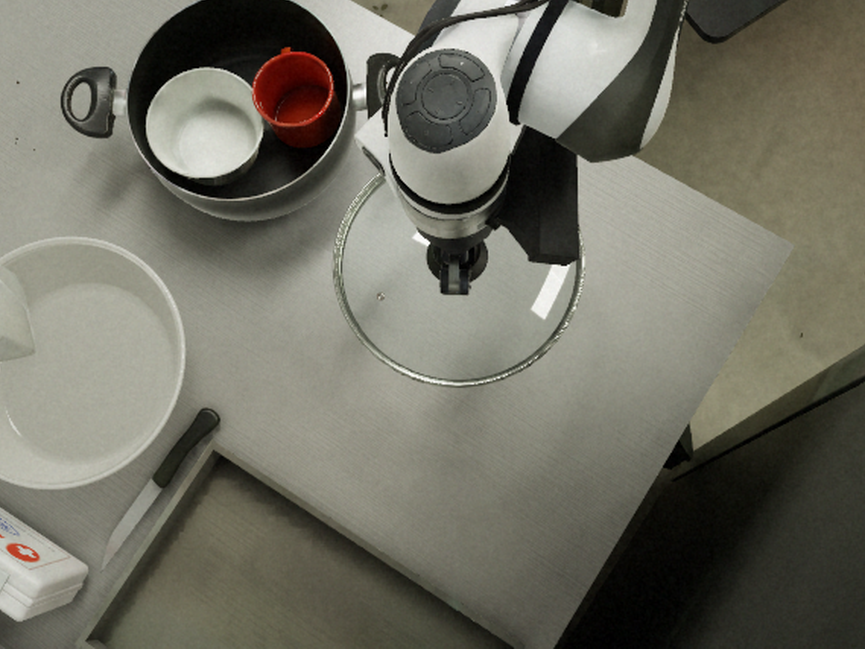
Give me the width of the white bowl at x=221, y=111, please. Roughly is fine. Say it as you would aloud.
thirteen centimetres
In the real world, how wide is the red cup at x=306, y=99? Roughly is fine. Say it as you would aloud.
nine centimetres
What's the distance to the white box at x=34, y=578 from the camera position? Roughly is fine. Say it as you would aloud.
one hundred nine centimetres
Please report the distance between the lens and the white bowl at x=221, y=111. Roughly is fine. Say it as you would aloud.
one hundred thirty-two centimetres
